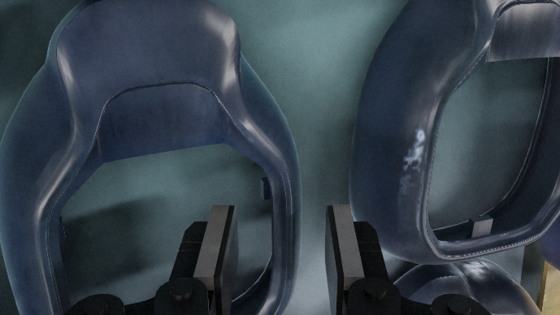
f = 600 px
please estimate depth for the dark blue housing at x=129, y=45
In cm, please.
Roughly 14.3 cm.
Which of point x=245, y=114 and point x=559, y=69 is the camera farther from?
Point x=559, y=69.
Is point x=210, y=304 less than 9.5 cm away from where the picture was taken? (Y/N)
N.
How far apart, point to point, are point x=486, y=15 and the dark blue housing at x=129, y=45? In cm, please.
Roughly 10.4 cm.
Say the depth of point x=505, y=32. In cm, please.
Roughly 18.1 cm.
